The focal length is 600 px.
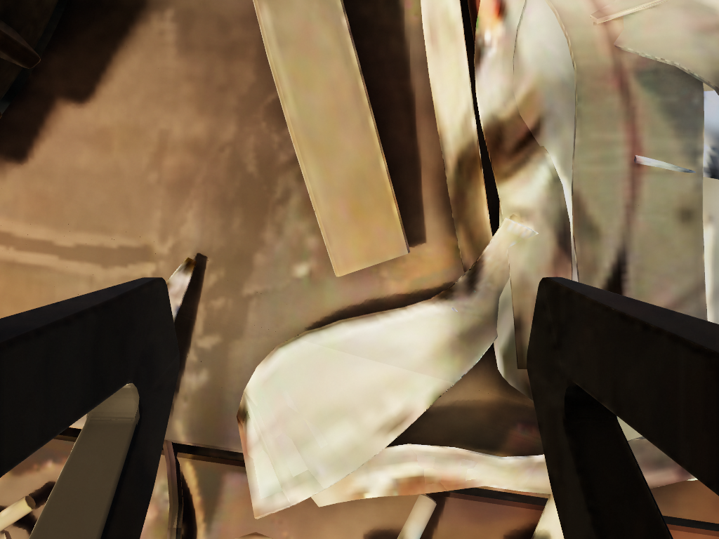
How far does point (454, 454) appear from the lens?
0.444 feet

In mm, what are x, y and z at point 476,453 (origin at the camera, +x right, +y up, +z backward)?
(26, -41, -135)

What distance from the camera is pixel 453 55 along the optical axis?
15.0 cm

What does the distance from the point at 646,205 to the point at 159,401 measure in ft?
0.336

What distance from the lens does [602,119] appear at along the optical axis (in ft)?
0.397

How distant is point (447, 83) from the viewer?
0.495 feet

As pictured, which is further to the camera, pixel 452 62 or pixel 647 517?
pixel 452 62

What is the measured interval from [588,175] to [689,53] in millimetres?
28

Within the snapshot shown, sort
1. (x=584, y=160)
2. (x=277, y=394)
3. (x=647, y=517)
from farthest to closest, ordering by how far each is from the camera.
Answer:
(x=277, y=394) > (x=584, y=160) > (x=647, y=517)

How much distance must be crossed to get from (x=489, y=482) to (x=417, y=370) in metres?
0.031

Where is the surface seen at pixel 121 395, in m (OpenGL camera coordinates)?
(-0.027, -0.014, -0.068)

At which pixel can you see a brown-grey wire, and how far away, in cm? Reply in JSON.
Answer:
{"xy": [172, 457], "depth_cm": 16.1}

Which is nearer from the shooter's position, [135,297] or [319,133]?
[135,297]

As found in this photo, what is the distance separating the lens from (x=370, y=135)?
144 mm

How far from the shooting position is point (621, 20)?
4.76 inches

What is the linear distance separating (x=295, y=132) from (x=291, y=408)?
6.5cm

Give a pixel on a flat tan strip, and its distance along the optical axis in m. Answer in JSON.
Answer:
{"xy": [367, 224], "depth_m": 0.148}

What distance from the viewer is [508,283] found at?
0.140 metres

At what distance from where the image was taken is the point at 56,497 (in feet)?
0.205
